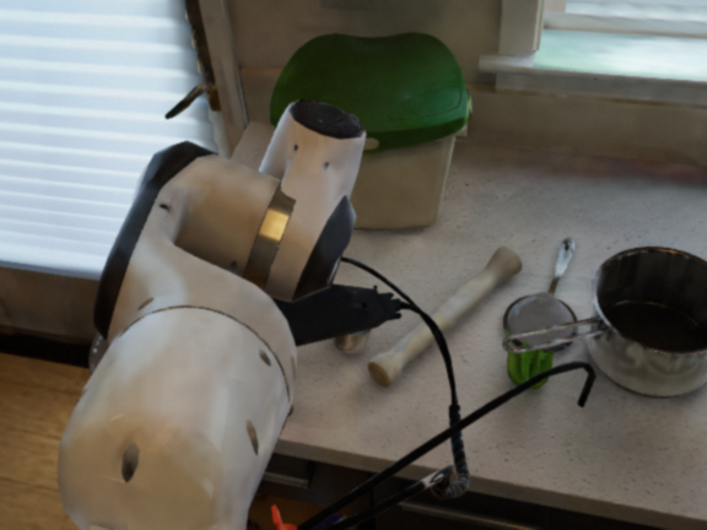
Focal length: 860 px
> How far from the wooden pounder near (497,269) is the spot at (401,147)?
a: 215 mm
b: 440 mm
a
> distance the spot at (343,28) and the steel saucepan near (665,308)
a: 341 mm
b: 1241 mm
c: 179 mm
d: 650 mm
d
> depth of the spot at (343,28)
a: 744 mm
b: 4685 mm
c: 2537 mm
d: 1374 mm
d
> How far is the spot at (427,180) from where the picture was taken?
a: 1230 mm
b: 2536 mm
a
> What's the depth of the conical kitchen utensil near (540,308) in this frame?
a: 1114 mm
b: 607 mm
a
